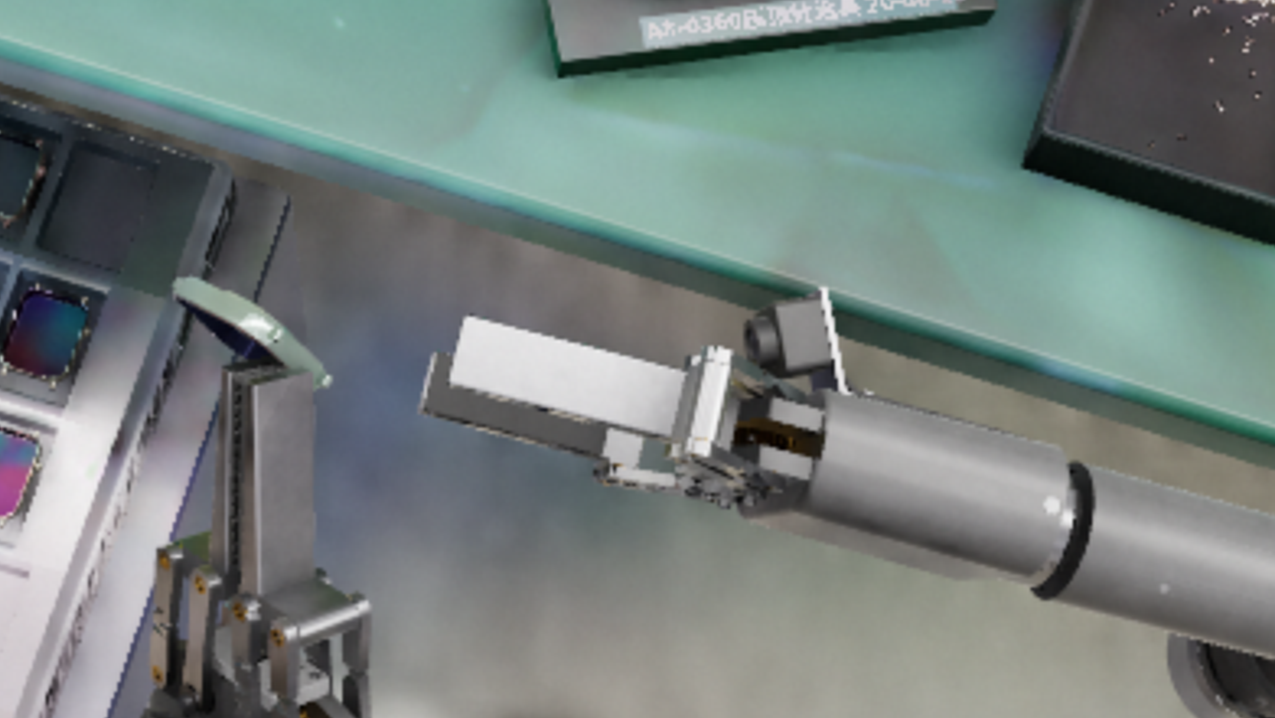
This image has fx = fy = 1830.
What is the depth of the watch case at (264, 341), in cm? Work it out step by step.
Real span ≈ 5.7 cm
Edges: (174, 281), (328, 384)
Span in the image = √((328 - 174)² + (384 - 281)²) = 185 px
Depth = focal length · real span / span in the image = 1830 · 5.7 / 185 = 56.4 cm
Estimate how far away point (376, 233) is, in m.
1.473
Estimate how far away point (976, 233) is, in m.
0.701
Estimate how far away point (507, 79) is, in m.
0.693
